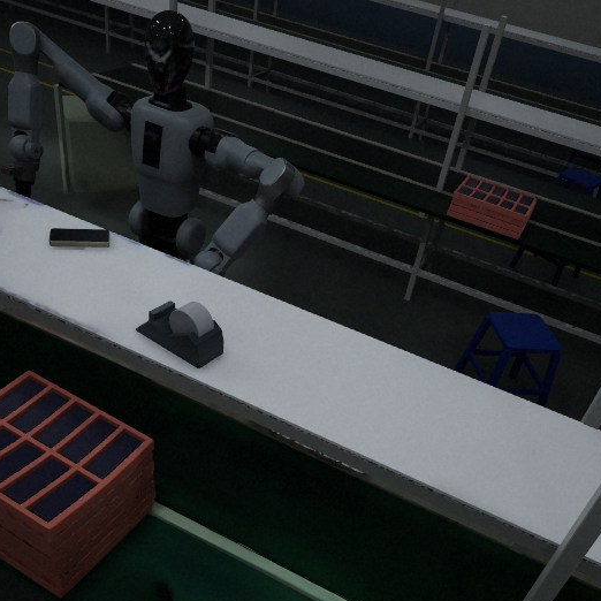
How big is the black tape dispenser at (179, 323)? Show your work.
True size ≈ 17.4 cm
Edges: (154, 308), (223, 351)
Apparent size = √((223 − 154)² + (351 − 308)²) = 81 px
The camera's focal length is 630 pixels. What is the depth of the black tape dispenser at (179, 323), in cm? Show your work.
Distance = focal length × true size ÷ apparent size = 630 × 17.4 ÷ 81 = 135.3 cm
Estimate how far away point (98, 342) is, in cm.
139.4
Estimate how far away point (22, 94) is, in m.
2.137
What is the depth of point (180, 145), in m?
2.133
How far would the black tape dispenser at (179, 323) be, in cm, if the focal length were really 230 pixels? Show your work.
Distance = focal length × true size ÷ apparent size = 230 × 17.4 ÷ 81 = 49.4 cm
